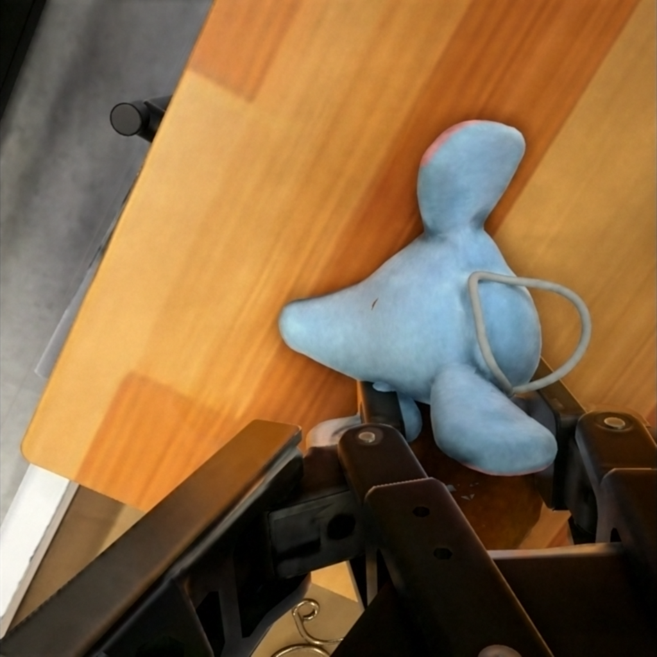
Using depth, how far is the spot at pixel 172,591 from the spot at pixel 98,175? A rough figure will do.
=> 69 centimeters
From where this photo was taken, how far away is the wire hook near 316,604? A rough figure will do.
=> 32 centimeters
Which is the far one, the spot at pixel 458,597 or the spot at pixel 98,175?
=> the spot at pixel 98,175
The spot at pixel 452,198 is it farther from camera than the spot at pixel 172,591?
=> yes
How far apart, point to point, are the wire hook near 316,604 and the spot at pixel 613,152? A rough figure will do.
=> 25 centimeters
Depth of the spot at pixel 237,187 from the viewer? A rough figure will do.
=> 15 centimeters
